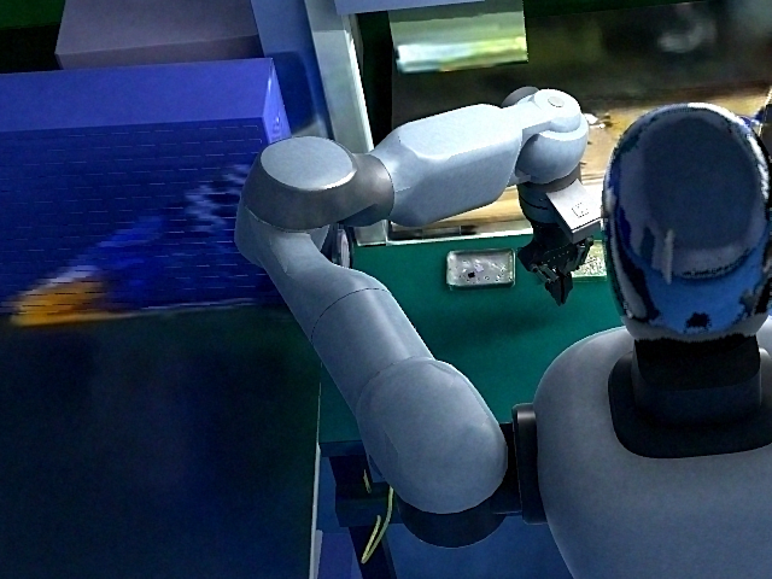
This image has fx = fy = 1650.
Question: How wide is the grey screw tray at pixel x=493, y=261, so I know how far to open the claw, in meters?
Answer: approximately 0.09 meters

